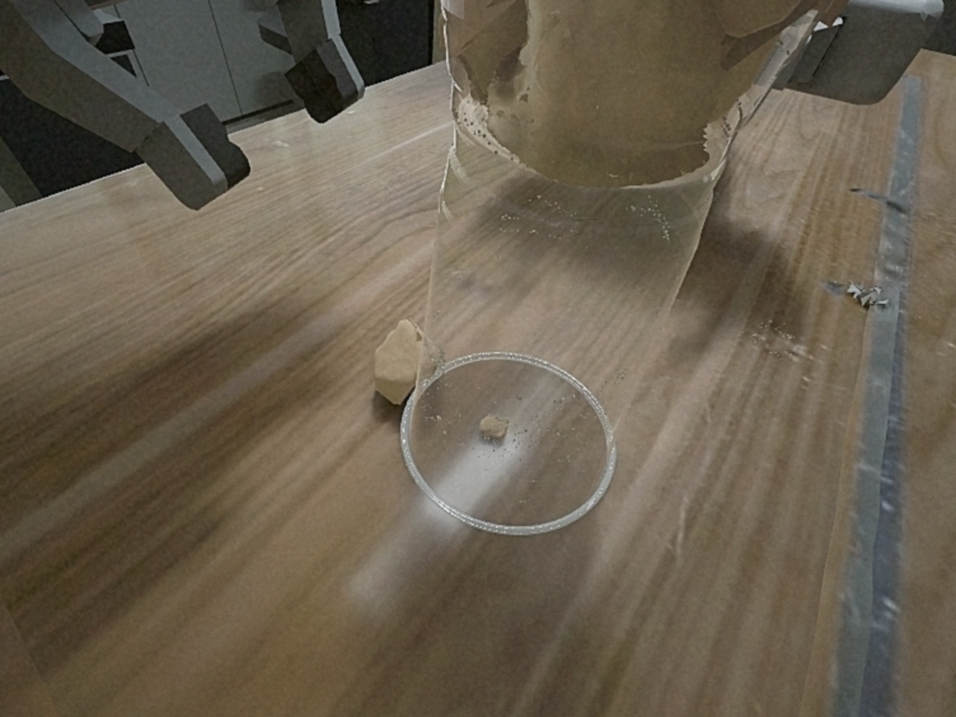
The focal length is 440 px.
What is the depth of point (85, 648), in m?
0.136
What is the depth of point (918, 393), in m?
0.232
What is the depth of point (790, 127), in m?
0.454
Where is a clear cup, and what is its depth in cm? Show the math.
Pixel: (546, 374)
Endpoints: (424, 314), (652, 353)
Apparent size = √((652 - 424)² + (353 - 314)²) = 231 px
Physical size ≈ 6.4 cm
Distance from the camera = focal length × physical size / apparent size = 440 × 6.4 / 231 = 12.2 cm
